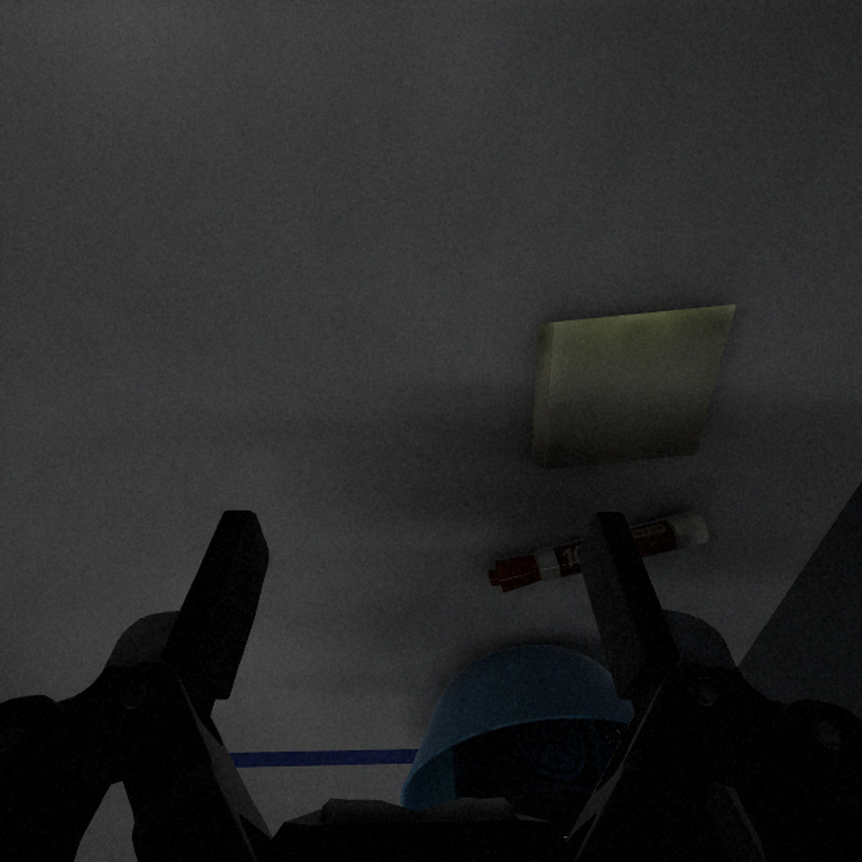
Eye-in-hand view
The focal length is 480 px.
Q: How far forward along the gripper's pointing direction does the red brown marker at (661, 539) sit relative to the gripper's fingertips?
A: around 6.3 cm
Q: Horizontal alignment with the red brown marker at (661, 539) requires moving which way, left or right?
A: right
Q: does the tool need to go right to center on the point at (200, 158)
A: no
